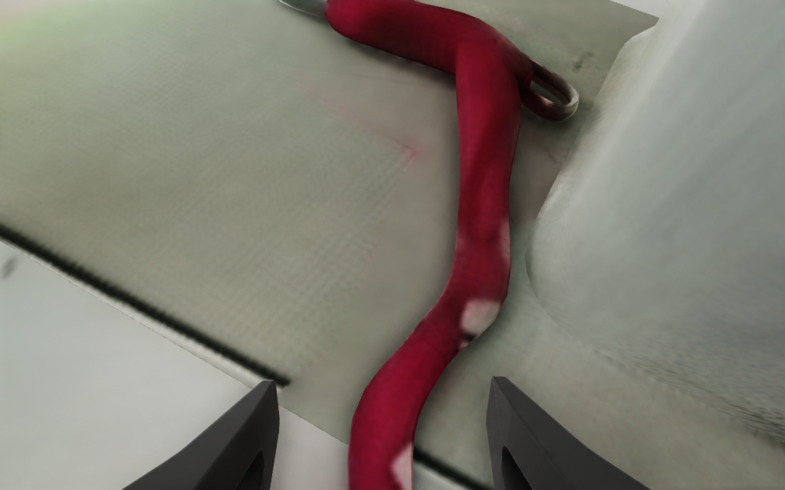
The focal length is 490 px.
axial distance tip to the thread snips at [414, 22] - 102 mm
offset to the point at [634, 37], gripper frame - right: 96 mm, up: 70 mm and forward: 118 mm
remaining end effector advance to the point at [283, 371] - 16 mm
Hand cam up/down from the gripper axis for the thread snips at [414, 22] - up
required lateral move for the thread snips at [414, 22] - right
